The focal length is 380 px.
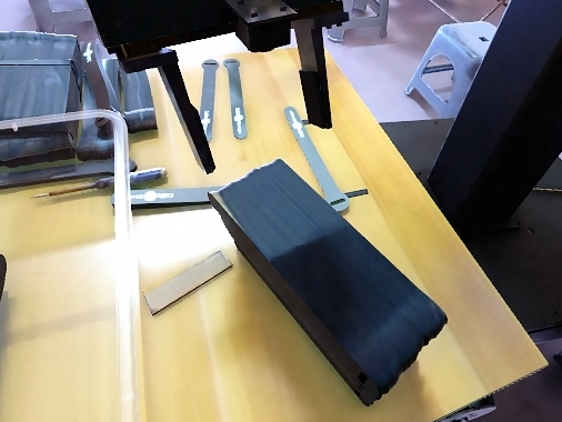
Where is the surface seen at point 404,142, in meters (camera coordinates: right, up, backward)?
(0.315, 0.179, -0.900)

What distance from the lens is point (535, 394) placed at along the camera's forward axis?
823 millimetres

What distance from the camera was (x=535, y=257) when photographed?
2.356ft

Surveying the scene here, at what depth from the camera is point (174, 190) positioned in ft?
1.523

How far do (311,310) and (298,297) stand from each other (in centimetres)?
1.4

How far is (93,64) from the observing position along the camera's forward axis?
0.544 metres

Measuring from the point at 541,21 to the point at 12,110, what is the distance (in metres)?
0.658

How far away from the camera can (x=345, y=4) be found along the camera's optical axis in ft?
5.014

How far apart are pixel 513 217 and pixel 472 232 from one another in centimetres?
11.3

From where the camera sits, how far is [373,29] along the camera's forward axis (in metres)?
1.744

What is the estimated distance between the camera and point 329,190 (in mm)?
478

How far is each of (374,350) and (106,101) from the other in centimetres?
44.3

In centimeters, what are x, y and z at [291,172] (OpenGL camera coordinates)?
(1.4, 4.0, -34.8)

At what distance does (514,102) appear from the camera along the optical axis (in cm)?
51.2

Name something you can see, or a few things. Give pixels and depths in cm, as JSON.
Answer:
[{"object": "dark green strap", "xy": [232, 73], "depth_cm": 61.3}]
